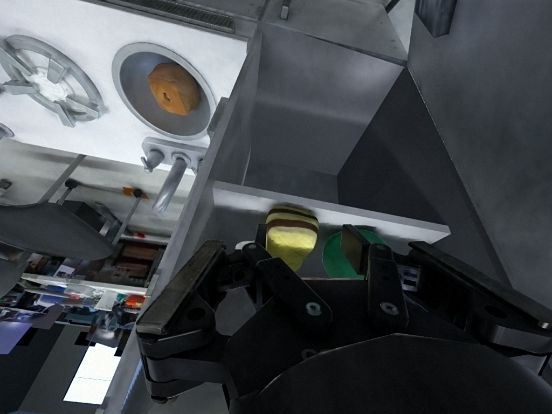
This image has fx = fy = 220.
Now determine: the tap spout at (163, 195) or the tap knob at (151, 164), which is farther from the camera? The tap knob.
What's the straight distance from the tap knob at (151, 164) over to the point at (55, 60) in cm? Approximately 18.6 cm.
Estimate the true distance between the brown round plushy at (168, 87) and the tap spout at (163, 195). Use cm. Approximately 17.8 cm.
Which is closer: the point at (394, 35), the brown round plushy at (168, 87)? The brown round plushy at (168, 87).
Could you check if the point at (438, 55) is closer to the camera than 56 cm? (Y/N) Y.
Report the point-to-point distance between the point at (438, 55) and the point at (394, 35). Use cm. Approximately 23.6 cm.
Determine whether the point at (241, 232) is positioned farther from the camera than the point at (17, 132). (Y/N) N.
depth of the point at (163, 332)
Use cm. Approximately 6.6 cm.
